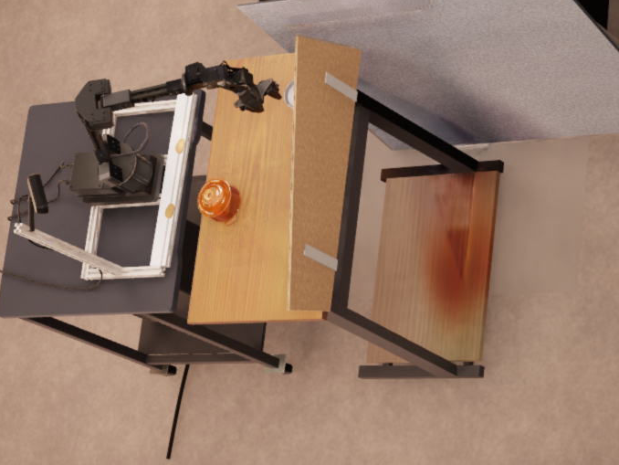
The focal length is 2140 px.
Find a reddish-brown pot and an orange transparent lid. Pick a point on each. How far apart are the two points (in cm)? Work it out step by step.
Reddish-brown pot: at (227, 217), depth ≈ 457.3 cm
Orange transparent lid: at (212, 192), depth ≈ 454.4 cm
Offset in the image plane ≈ 6.3 cm
Depth offset = 457.3 − 454.4 = 2.9 cm
Total distance = √(offset in the image plane² + depth offset²) = √(6.3² + 2.9²) = 6.9 cm
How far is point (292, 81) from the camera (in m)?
4.53
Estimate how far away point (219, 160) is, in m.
4.64
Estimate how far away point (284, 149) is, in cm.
455.8
